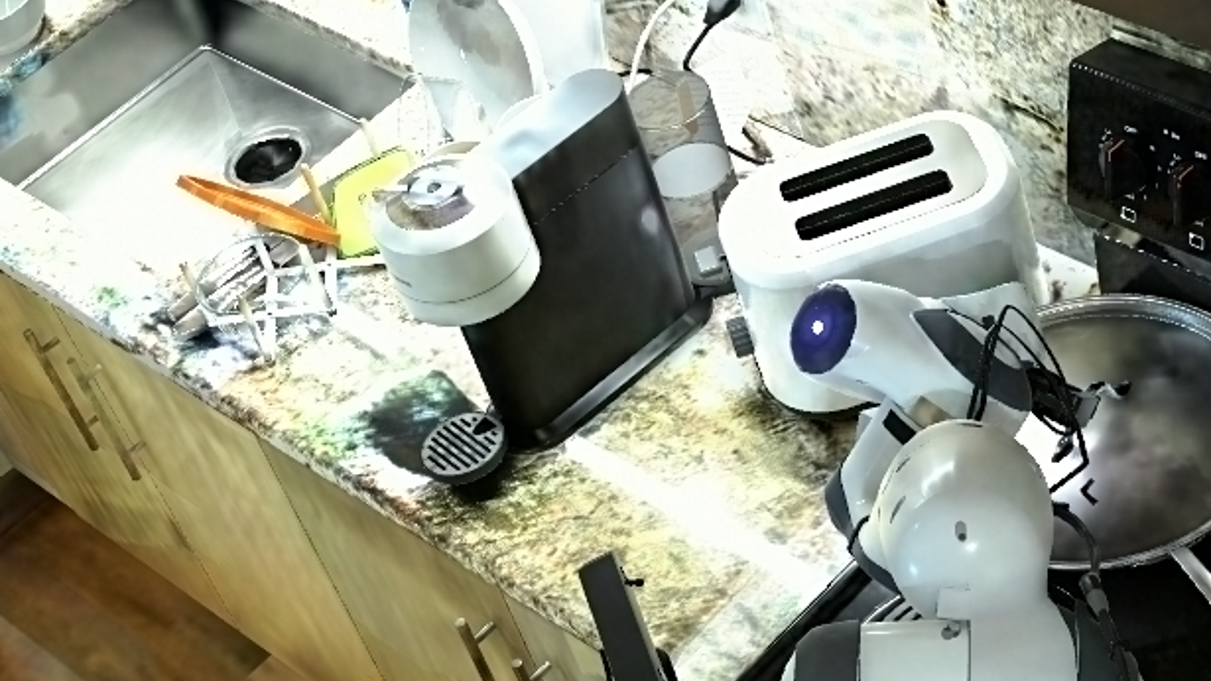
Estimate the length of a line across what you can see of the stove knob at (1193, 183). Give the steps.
Physical size ≈ 5.1 cm
Opposite edges: (1189, 161), (1200, 220)
Size in pixels = sqrt((1200 - 1189)^2 + (220 - 161)^2) = 60 px
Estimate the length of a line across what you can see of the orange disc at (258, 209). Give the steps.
Physical size ≈ 18.1 cm
Opposite edges: (177, 182), (342, 237)
Size in pixels = sqrt((342 - 177)^2 + (237 - 182)^2) = 174 px
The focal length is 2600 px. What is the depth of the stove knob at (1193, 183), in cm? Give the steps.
Depth = focal length * physical size / size in pixels = 2600 * 5.1 / 60 = 221.0 cm
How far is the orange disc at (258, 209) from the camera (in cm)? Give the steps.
Depth = focal length * physical size / size in pixels = 2600 * 18.1 / 174 = 270.5 cm
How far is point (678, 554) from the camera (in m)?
2.39
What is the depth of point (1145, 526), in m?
2.14
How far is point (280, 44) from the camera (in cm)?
326.5
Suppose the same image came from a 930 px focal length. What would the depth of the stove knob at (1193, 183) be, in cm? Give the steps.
Depth = focal length * physical size / size in pixels = 930 * 5.1 / 60 = 79.0 cm
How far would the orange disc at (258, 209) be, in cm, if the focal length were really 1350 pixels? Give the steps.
Depth = focal length * physical size / size in pixels = 1350 * 18.1 / 174 = 140.4 cm
